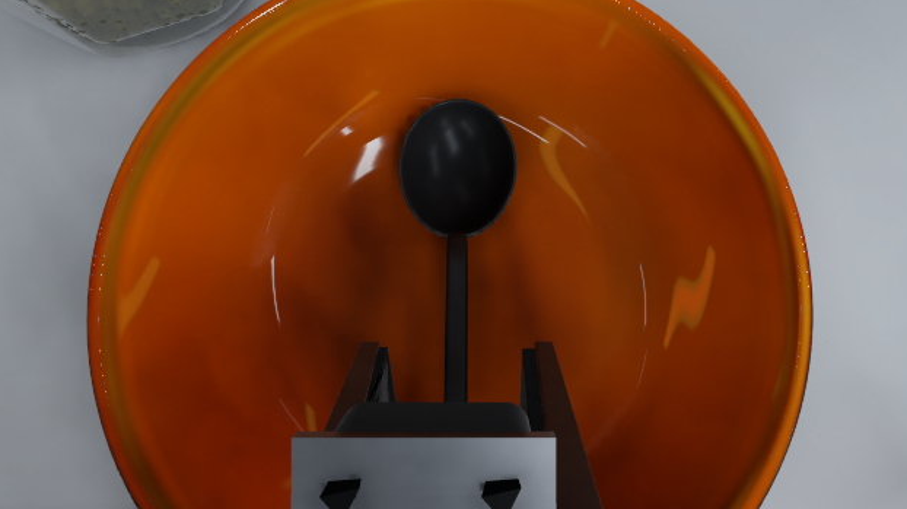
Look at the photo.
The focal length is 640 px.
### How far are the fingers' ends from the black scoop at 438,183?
9.3 cm

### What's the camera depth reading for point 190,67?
18.6 cm

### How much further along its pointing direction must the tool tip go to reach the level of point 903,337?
7.8 cm

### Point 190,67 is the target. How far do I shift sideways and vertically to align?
Left 7.9 cm / up 6.5 cm

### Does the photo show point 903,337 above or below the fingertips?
Above

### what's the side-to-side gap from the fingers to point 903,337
Right 16.5 cm

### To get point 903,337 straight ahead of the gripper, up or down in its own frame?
Down

